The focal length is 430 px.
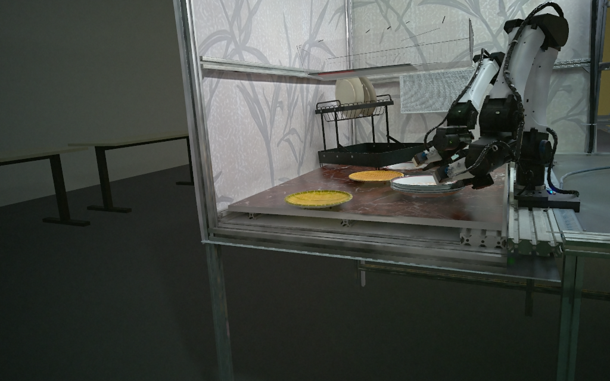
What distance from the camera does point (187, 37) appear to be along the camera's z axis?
3.417ft

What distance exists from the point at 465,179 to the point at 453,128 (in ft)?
1.119

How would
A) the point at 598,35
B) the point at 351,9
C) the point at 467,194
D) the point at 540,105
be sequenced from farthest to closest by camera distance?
the point at 351,9 > the point at 598,35 > the point at 467,194 > the point at 540,105

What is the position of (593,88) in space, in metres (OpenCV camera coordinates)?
(1.141, -0.405, 1.701)

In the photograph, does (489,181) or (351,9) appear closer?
(489,181)

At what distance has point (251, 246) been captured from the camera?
1085 millimetres

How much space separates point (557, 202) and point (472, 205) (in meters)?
0.182

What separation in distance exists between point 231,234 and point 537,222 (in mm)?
710

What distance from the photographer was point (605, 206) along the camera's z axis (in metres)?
1.006

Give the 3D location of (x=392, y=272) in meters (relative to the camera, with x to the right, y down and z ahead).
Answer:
(0.457, 0.429, 2.230)

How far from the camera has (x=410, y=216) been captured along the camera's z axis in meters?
0.983

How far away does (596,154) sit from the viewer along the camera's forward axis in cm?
173.2

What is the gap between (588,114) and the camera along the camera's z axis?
5.753 feet

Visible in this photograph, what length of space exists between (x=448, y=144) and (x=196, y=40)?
30.88 inches

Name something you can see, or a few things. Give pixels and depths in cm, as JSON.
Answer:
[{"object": "white plate", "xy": [425, 196], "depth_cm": 112.0}, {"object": "white mesh basket", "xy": [401, 111], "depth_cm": 203.2}, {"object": "clear plastic tray", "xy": [387, 53], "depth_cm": 85.3}, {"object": "black dish rack", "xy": [361, 154], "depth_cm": 159.0}, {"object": "yellow round plate", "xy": [334, 199], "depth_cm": 115.1}]

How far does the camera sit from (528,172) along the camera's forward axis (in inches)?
39.52

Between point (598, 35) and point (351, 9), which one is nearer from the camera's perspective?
point (598, 35)

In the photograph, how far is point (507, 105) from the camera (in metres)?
0.917
